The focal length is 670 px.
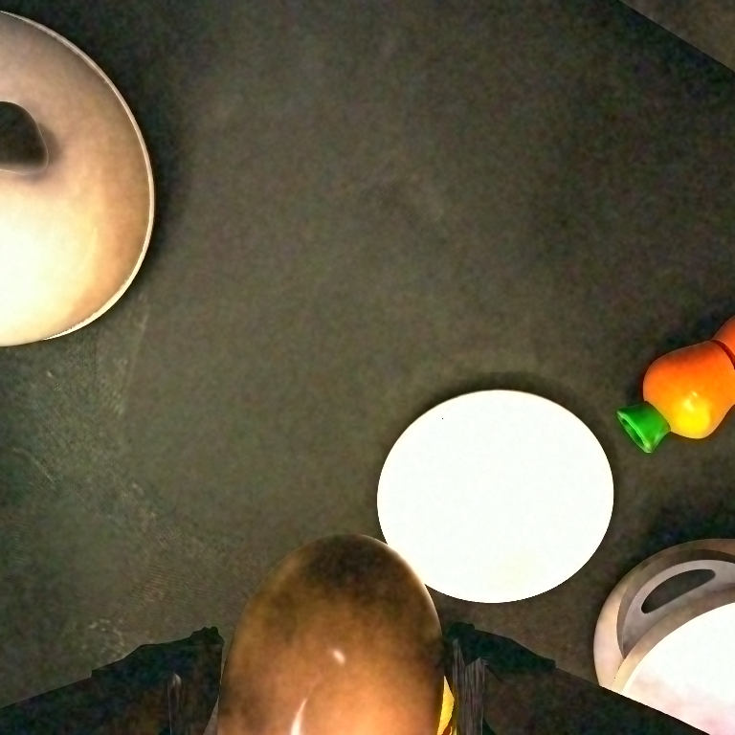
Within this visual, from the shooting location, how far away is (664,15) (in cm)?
21.1

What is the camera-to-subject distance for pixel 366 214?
0.270 meters

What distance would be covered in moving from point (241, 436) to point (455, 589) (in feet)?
0.387

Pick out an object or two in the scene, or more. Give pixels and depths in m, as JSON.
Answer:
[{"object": "orange toy vegetable", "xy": [683, 384], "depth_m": 0.252}, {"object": "white saucer", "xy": [494, 506], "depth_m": 0.300}]

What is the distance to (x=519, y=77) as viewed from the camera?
254 millimetres

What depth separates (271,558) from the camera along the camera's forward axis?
315mm

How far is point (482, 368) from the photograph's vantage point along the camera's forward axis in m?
0.286

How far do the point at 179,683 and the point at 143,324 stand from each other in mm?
199

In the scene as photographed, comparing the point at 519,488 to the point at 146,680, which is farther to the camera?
the point at 519,488

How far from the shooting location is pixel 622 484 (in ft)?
0.977

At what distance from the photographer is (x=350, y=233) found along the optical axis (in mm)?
272

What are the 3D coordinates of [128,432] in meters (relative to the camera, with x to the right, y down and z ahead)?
(-0.107, 0.029, 0.300)

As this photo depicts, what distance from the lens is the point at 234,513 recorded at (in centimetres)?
30.9

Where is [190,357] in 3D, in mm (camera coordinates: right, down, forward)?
(-76, -4, 289)

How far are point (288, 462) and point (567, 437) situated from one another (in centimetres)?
12.2

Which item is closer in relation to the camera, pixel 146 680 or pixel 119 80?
pixel 146 680

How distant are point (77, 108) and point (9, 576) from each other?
0.226m
